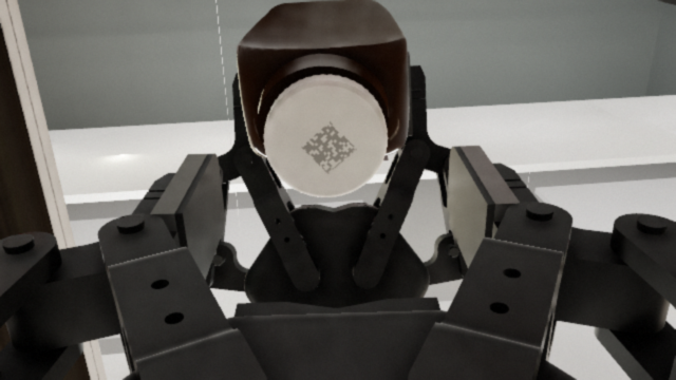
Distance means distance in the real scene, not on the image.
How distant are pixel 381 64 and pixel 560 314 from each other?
0.106 metres

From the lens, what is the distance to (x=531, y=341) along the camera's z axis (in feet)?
0.231

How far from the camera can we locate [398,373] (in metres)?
0.075

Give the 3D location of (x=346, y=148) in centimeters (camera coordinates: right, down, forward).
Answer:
(0.3, -1.3, 17.9)

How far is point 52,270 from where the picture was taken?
0.342ft

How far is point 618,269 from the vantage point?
0.341 feet

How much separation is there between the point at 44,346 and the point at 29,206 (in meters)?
1.085

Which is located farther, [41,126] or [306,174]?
[41,126]

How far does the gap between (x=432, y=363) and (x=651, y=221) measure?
6.2 centimetres

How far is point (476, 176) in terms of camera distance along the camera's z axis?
13.0 centimetres

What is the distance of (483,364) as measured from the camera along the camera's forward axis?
63mm

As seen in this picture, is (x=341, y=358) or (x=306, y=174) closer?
(x=341, y=358)

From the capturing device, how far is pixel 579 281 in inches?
4.22

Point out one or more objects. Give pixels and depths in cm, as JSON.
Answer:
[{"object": "dark brown juice bottle", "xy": [333, 36], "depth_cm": 20.7}]

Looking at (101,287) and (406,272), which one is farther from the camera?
(406,272)

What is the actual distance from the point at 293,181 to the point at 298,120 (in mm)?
20

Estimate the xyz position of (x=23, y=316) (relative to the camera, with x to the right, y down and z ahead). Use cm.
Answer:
(-5.6, 2.2, 10.4)

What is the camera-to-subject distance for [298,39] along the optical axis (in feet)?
0.670
